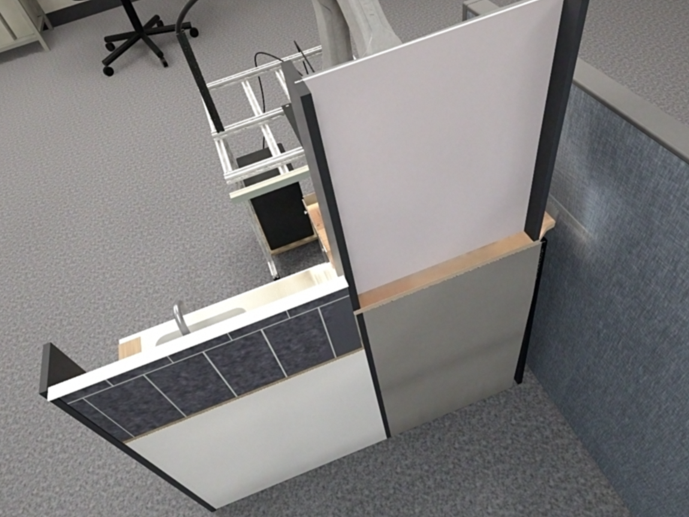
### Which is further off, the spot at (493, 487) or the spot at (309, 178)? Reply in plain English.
The spot at (309, 178) is deeper.

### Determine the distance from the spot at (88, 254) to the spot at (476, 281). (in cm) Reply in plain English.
It comes to 164 cm.

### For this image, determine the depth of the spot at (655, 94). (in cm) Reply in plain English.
I'd estimate 201 cm.

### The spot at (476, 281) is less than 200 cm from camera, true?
yep

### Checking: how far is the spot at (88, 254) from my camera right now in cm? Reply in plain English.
The camera is 193 cm from the spot at (88, 254).

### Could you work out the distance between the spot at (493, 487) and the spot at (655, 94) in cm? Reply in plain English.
Somewhere around 173 cm.

